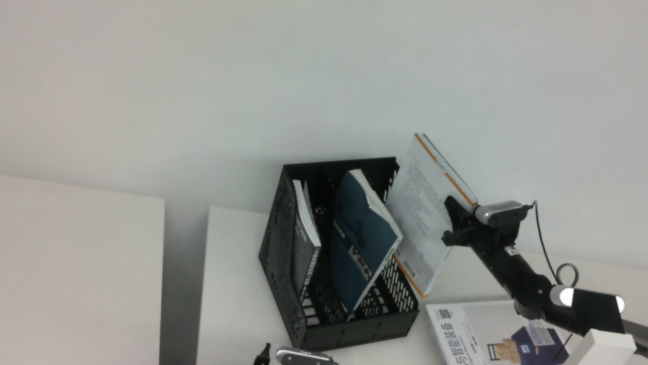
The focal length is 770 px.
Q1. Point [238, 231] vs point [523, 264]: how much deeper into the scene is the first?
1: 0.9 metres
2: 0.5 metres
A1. 2

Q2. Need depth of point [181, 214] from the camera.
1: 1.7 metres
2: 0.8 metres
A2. 1

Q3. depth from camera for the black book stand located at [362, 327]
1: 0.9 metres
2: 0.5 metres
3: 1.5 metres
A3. 3

